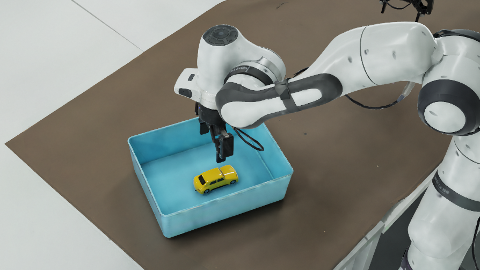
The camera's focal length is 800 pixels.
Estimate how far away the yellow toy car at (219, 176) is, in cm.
190.9
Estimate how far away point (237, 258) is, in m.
1.758
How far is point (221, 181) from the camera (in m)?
1.874
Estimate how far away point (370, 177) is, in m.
1.951
